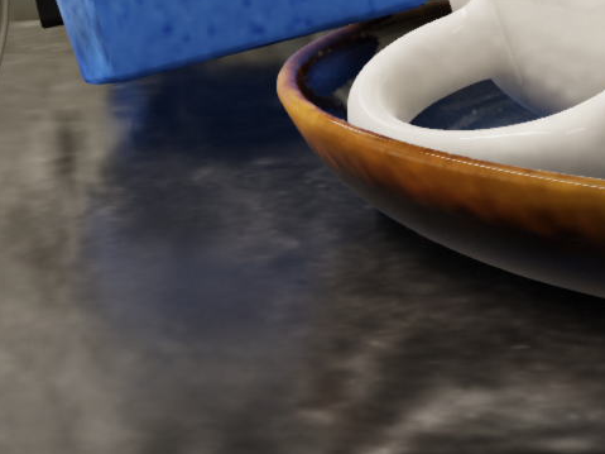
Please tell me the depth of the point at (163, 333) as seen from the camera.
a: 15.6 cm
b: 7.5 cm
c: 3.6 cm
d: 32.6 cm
d: 32.6 cm

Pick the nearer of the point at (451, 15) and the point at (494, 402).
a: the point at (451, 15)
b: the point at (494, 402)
b: the point at (494, 402)

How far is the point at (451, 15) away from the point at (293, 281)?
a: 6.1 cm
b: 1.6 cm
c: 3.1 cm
a: 6.1 cm

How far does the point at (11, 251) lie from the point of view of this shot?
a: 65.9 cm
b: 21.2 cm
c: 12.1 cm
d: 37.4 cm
d: 37.4 cm

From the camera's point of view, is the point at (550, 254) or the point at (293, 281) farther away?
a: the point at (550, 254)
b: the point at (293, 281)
b: the point at (293, 281)

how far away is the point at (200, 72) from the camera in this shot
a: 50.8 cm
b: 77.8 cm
a: 50.8 cm

